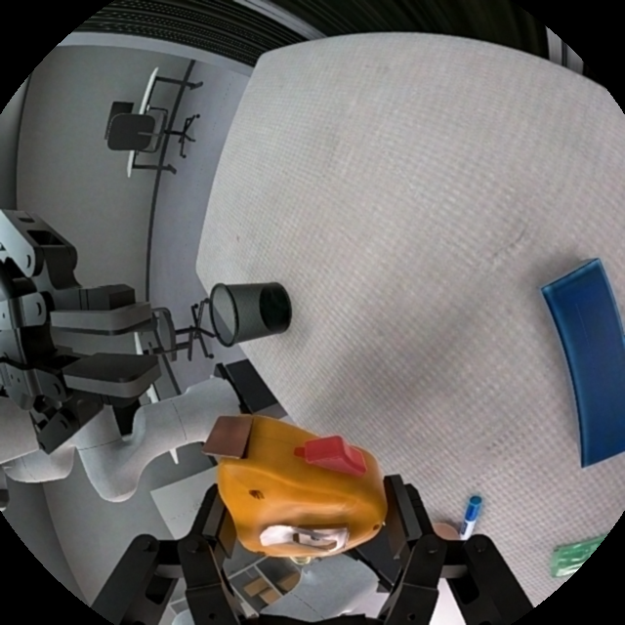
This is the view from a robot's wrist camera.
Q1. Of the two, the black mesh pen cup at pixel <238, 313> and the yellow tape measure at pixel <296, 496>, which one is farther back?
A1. black mesh pen cup

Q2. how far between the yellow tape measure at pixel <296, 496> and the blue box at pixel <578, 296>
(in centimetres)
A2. 19.7

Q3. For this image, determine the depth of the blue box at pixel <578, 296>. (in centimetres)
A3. 10.2

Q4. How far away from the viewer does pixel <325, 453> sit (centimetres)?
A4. 7.7

